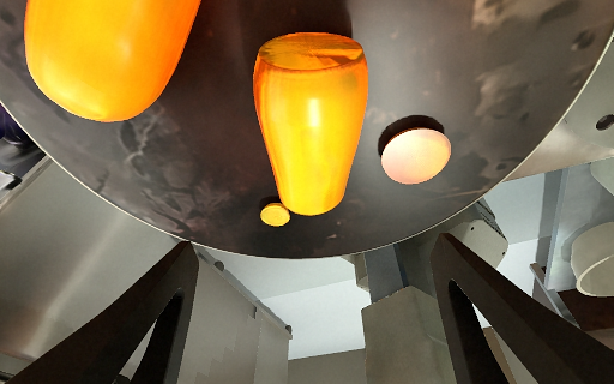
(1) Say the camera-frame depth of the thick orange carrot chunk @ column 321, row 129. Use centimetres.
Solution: 13.9 centimeters.
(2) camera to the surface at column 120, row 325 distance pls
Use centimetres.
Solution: 6.6 centimeters.
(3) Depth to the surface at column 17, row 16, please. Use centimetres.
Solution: 15.6 centimeters.
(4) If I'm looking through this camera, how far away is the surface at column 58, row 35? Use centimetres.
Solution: 11.6 centimeters.
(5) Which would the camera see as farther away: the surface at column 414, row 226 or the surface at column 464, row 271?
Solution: The surface at column 414, row 226.
